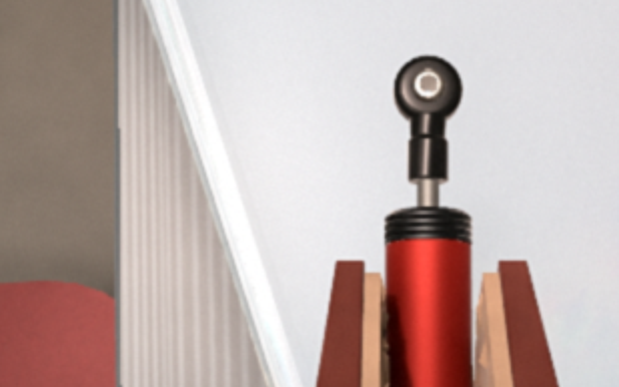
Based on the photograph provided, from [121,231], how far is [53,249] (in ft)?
2.57

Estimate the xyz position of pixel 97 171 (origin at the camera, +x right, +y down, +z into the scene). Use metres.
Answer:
(-0.171, -0.017, 1.010)

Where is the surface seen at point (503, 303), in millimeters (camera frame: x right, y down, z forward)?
(23, 13, 142)

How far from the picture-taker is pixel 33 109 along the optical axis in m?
1.02

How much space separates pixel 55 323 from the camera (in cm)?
74.9

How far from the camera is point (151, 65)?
0.24m

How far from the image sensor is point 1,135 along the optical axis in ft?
3.35

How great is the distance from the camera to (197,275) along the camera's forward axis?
0.760 ft

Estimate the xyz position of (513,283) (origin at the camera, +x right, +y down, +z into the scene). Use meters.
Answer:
(0.024, 0.011, 0.145)

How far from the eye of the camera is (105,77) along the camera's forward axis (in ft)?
3.37

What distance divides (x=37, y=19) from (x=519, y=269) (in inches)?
37.02

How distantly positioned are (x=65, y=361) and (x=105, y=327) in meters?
0.03

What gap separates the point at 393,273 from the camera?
6.17 inches

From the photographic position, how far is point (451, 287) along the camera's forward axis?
154 millimetres

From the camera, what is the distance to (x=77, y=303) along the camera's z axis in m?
0.75
